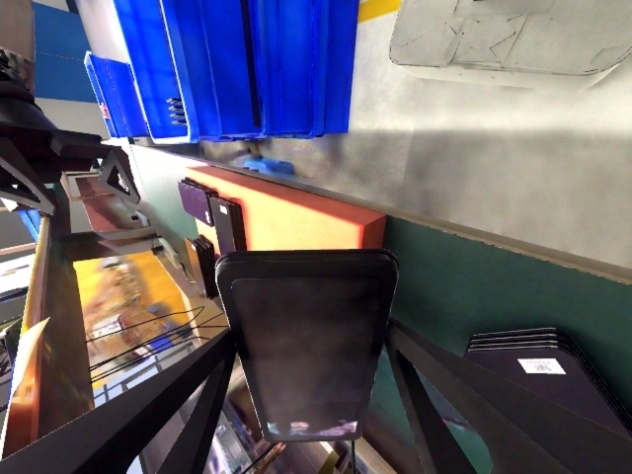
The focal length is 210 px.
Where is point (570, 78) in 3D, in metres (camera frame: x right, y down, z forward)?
(0.547, -0.341, 0.452)

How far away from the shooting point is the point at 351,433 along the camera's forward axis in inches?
5.91

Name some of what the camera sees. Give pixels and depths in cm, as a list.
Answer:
- black phone (492,336): 20.5 cm

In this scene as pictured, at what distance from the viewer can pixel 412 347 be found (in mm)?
79

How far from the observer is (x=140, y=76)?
2.421 ft

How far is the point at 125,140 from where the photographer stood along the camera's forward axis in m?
1.187

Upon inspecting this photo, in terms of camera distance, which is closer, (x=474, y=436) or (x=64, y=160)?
(x=474, y=436)

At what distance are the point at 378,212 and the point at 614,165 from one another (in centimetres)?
82.1

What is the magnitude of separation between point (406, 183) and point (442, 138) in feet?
0.696

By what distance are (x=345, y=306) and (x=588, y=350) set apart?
0.752 feet

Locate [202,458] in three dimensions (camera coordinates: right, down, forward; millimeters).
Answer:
(-41, 80, 76)

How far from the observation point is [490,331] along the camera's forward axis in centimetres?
21.3

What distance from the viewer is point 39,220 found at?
1.027 meters

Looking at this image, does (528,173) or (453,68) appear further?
(528,173)

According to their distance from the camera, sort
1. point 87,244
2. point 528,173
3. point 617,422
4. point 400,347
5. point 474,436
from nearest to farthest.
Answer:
point 400,347 < point 617,422 < point 474,436 < point 528,173 < point 87,244

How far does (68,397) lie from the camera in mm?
456

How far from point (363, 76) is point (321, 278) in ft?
3.782

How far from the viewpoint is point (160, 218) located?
1182 millimetres
